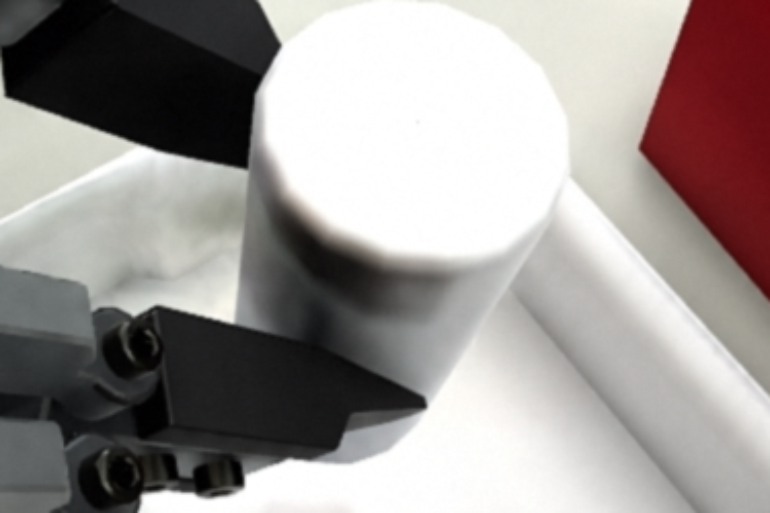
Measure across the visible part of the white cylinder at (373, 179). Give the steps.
Real size ≈ 3.3 cm
Opposite edges: (252, 126), (532, 248)
Apparent size = √((532 − 252)² + (248 − 126)²) = 305 px
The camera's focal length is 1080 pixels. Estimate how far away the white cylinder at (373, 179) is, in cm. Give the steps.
Distance from the camera = focal length × real size ÷ apparent size = 1080 × 3.3 ÷ 305 = 11.7 cm
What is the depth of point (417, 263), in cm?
11.3
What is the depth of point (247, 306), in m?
0.149
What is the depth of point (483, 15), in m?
0.328
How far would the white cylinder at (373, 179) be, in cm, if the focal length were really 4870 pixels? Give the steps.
Distance from the camera = focal length × real size ÷ apparent size = 4870 × 3.3 ÷ 305 = 52.7 cm
